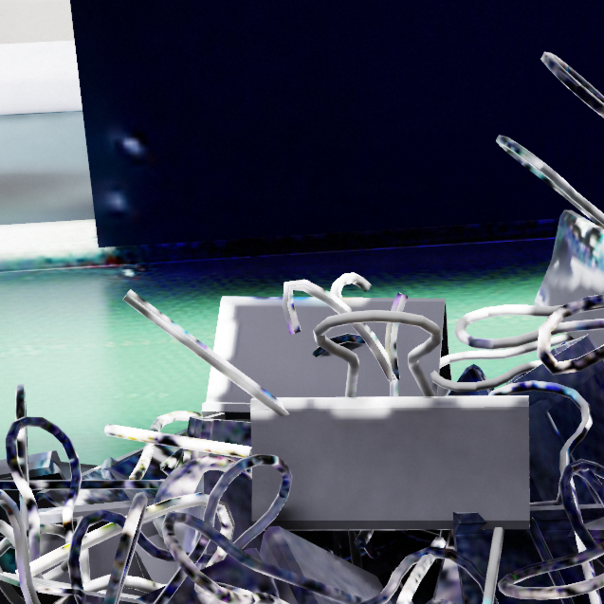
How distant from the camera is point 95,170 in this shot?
71.8cm

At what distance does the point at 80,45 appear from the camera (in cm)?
70.4

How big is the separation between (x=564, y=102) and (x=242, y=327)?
0.347 metres

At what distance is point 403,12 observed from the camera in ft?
2.323

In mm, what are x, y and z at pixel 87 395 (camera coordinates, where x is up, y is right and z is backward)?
(-30, -69, -585)

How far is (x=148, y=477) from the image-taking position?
16.27 inches

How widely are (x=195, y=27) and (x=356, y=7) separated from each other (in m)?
0.062

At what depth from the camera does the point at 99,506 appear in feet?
1.239

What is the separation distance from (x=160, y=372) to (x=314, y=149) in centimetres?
15.3

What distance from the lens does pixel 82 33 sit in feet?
2.304

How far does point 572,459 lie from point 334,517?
0.200 ft

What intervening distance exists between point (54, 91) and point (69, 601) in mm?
741

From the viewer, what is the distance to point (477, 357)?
1.320ft

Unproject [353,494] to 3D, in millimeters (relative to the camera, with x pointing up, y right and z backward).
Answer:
(-35, 9, -332)

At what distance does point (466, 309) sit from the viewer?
654 millimetres

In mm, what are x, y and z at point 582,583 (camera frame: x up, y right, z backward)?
(-44, 44, -283)

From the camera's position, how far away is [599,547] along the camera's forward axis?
0.304 meters
